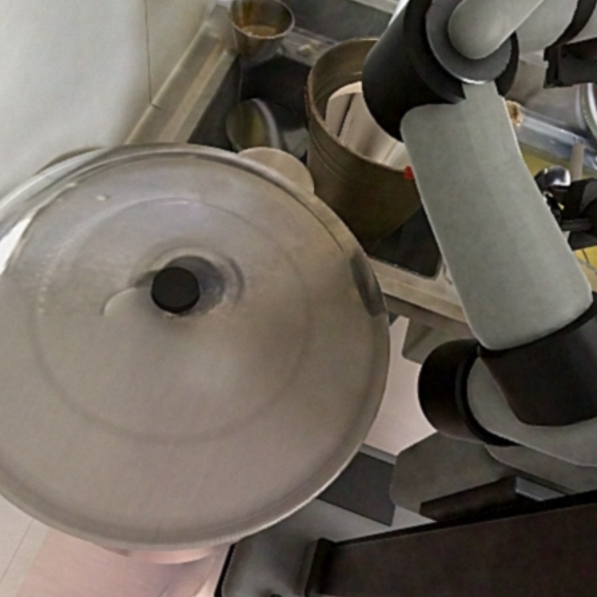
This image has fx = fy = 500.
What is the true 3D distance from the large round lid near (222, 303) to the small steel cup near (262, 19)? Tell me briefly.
approx 814 mm
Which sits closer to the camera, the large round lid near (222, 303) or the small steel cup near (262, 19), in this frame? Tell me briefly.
The large round lid.
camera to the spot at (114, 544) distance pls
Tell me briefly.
387 mm, roughly.
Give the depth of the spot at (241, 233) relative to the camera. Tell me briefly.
555 mm or so.
